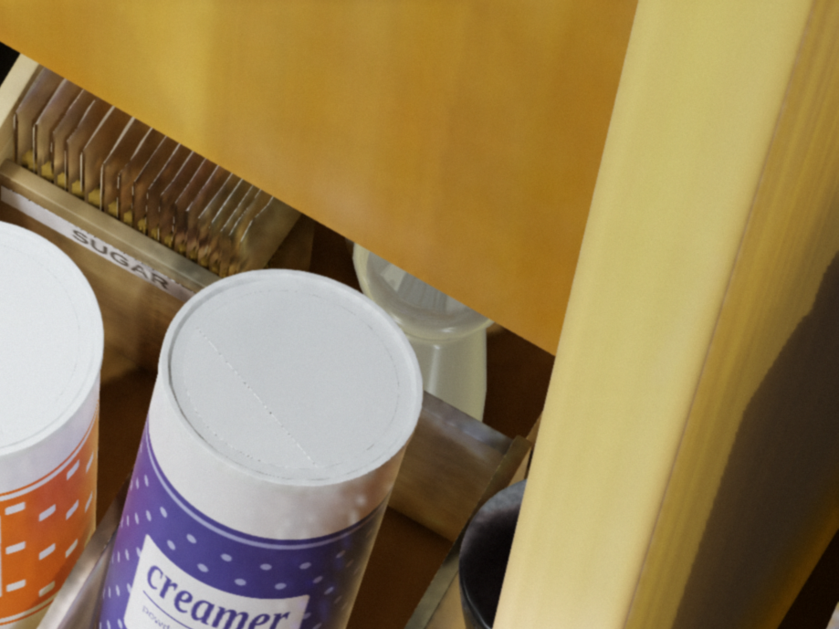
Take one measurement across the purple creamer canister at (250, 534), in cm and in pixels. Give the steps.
Real span ≈ 7.5 cm
Endpoints: (127, 492), (364, 574)
Apparent span = √((364 − 127)² + (574 − 492)²) = 251 px
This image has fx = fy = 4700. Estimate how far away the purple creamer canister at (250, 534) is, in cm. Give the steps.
Distance = focal length × real span / apparent span = 4700 × 7.5 / 251 = 140.4 cm
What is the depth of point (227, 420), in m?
1.35
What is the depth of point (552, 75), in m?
0.96
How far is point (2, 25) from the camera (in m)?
1.09
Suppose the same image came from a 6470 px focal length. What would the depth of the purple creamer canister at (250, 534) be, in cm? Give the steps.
Distance = focal length × real span / apparent span = 6470 × 7.5 / 251 = 193.3 cm
